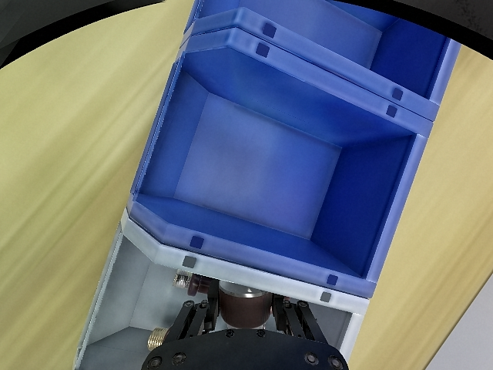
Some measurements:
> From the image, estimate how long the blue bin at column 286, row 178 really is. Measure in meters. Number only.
0.172
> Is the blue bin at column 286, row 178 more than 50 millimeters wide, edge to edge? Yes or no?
yes
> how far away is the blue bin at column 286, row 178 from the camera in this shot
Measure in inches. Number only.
7.7
